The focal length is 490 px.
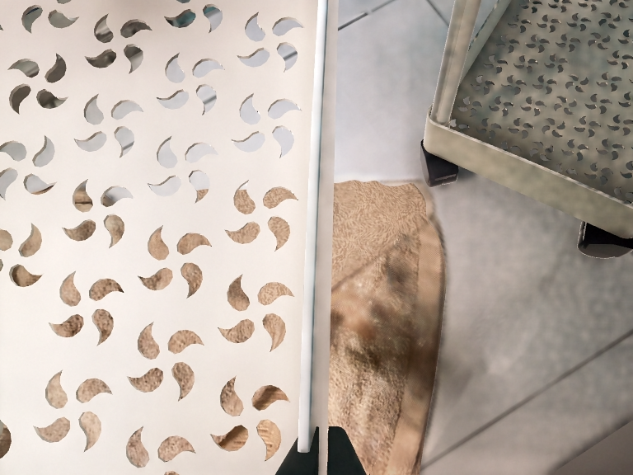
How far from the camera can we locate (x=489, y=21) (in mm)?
444

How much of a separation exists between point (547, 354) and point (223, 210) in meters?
0.377

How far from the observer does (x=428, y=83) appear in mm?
500

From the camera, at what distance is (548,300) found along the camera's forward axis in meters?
0.436

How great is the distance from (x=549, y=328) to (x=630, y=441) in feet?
0.353

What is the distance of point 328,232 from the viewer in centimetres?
12.5

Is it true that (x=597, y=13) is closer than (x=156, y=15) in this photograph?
No

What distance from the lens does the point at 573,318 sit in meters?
0.431

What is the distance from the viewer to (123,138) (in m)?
0.502

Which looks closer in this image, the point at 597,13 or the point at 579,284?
the point at 579,284

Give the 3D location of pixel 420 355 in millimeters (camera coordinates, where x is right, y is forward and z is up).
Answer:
(89, 419, -101)

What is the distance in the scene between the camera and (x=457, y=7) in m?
0.295

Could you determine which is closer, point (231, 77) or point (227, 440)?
point (231, 77)

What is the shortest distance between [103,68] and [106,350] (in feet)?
0.285

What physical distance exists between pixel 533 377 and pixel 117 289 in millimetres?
368

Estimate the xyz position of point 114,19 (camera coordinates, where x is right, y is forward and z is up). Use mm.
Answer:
(-65, 158, 70)

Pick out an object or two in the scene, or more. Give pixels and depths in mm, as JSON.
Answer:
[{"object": "white perforated shelf", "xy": [27, 358], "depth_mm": 138}]

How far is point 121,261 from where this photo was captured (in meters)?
0.142
